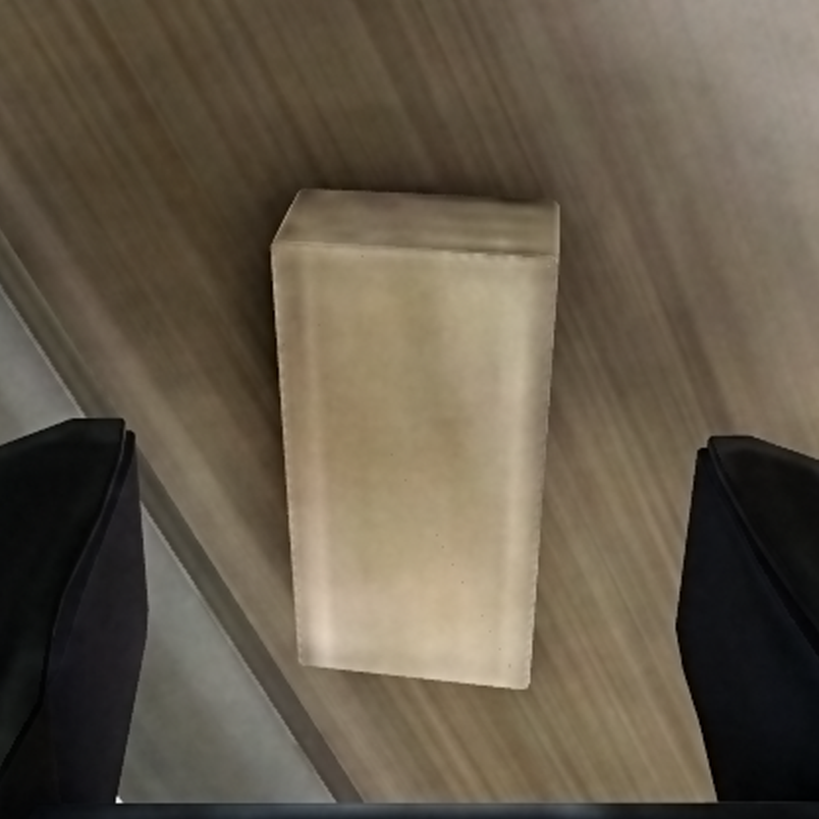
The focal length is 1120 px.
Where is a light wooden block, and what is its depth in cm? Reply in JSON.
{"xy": [389, 503], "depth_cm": 12.8}
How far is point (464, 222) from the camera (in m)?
0.118
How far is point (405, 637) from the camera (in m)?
0.138
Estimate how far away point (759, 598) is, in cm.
8.8
